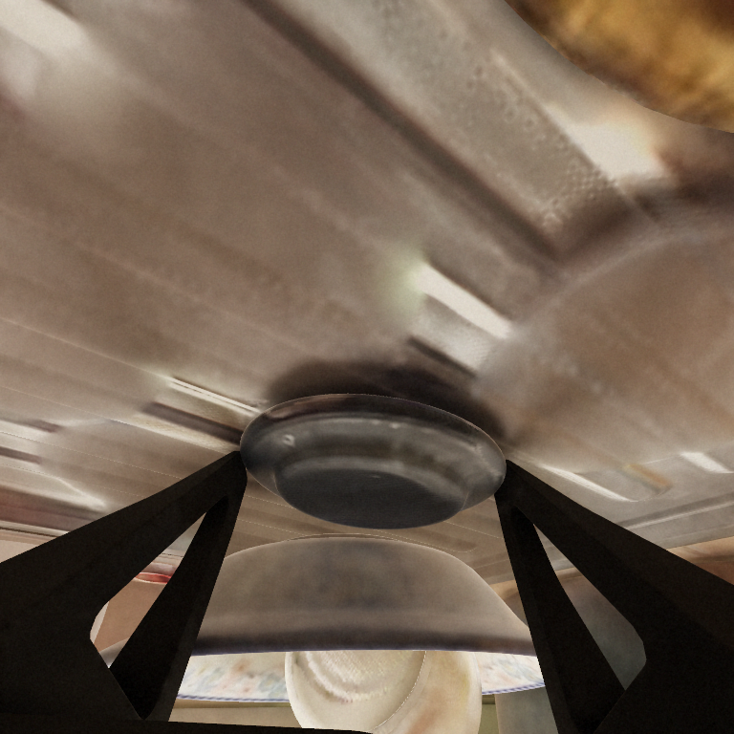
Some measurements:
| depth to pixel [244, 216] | 61 mm |
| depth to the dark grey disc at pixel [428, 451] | 90 mm |
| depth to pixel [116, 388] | 99 mm |
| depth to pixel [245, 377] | 92 mm |
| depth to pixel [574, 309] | 70 mm |
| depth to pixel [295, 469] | 96 mm |
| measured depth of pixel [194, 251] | 65 mm |
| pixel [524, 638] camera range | 106 mm |
